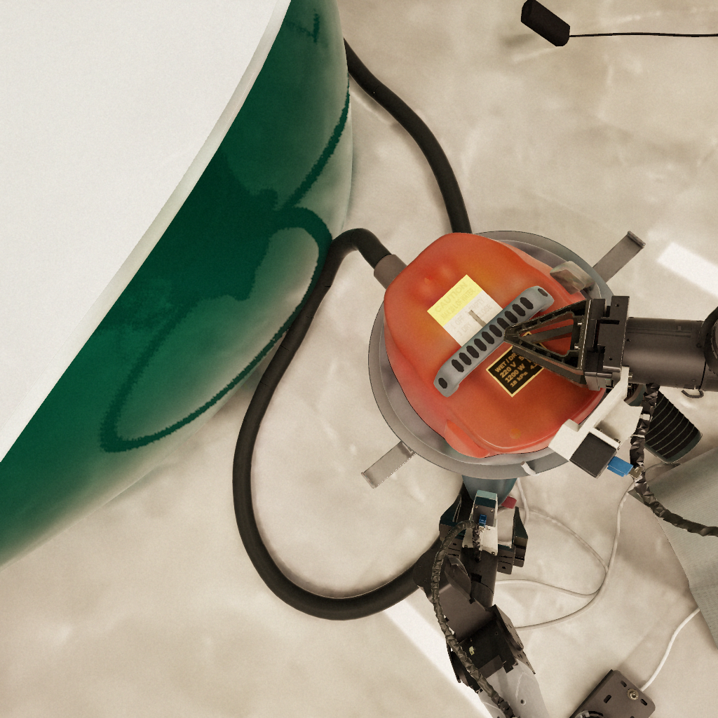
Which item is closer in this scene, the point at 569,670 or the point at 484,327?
the point at 484,327

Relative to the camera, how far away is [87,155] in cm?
98.7

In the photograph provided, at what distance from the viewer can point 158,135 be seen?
1.027 metres

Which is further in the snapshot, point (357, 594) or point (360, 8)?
point (360, 8)

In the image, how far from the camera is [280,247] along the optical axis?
2.317 ft

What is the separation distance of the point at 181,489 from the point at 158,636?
30.4 cm

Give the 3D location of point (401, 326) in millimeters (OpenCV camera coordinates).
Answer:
(48, -37, 555)

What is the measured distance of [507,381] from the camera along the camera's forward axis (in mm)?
501

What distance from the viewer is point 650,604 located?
0.796 metres

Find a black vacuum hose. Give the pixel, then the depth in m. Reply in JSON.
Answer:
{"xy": [346, 605], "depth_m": 0.897}

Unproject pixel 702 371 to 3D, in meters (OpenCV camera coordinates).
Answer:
(0.266, 0.010, 0.377)

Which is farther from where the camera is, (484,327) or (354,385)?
(354,385)

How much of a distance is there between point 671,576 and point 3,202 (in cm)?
137.4

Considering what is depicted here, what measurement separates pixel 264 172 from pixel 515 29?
0.780 meters

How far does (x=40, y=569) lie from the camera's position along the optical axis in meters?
1.144

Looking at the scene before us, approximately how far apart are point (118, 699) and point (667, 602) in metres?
1.088

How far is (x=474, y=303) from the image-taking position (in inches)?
20.90

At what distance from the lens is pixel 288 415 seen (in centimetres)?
103.3
